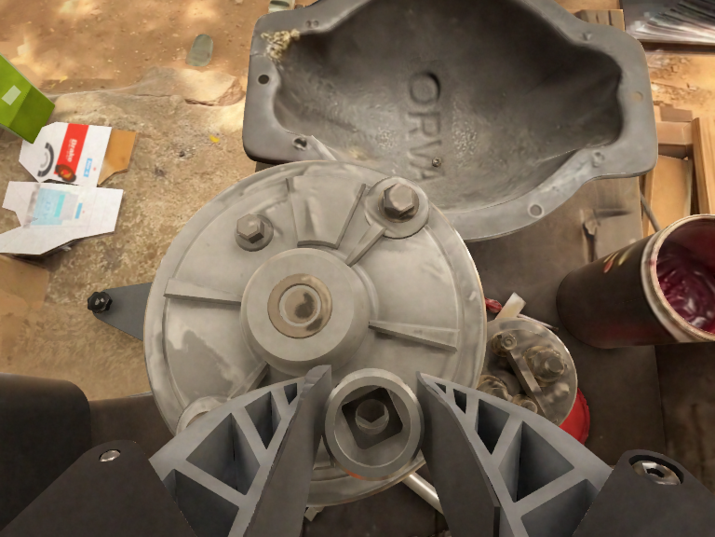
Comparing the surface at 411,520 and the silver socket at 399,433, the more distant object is the surface at 411,520.
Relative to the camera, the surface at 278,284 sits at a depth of 0.142 metres.
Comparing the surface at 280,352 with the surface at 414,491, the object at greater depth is the surface at 414,491.
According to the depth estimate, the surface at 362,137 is 0.502 metres from the camera.
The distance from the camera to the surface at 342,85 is 0.485 metres.
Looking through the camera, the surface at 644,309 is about 0.375 metres away.
